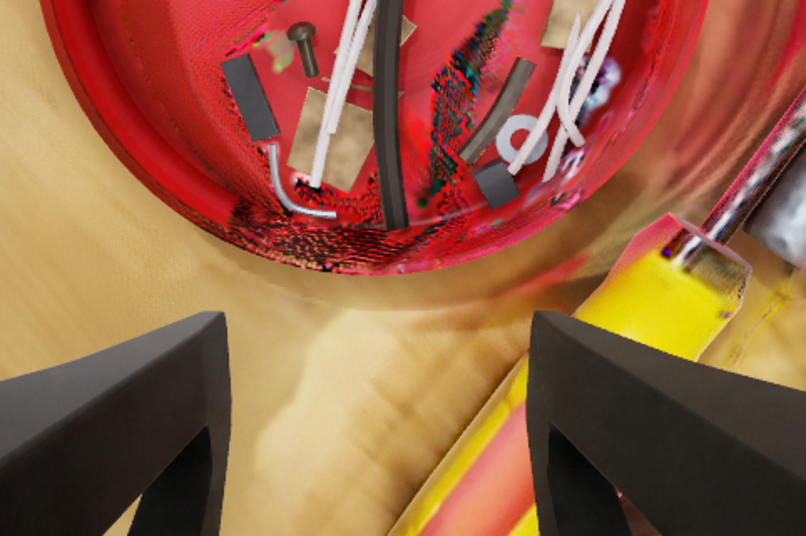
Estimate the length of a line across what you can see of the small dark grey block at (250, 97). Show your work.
Physical size ≈ 1.6 cm
Edges: (234, 57), (266, 138)
Size in pixels = √((266 - 234)² + (138 - 57)²) = 87 px
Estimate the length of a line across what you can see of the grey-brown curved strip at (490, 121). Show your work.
Physical size ≈ 2.2 cm
Edges: (466, 161), (529, 60)
Size in pixels = √((529 - 466)² + (161 - 60)²) = 119 px
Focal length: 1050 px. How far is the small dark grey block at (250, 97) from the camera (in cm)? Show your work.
Distance = focal length × physical size / size in pixels = 1050 × 1.6 / 87 = 19.3 cm
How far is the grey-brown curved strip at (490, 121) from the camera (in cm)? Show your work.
Distance = focal length × physical size / size in pixels = 1050 × 2.2 / 119 = 19.4 cm
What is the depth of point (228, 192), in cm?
20.0
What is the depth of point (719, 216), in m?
0.189
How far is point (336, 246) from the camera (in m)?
0.196
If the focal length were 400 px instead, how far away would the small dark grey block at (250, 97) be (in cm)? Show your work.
Distance = focal length × physical size / size in pixels = 400 × 1.6 / 87 = 7.4 cm
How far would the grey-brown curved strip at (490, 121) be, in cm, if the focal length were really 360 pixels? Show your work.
Distance = focal length × physical size / size in pixels = 360 × 2.2 / 119 = 6.7 cm
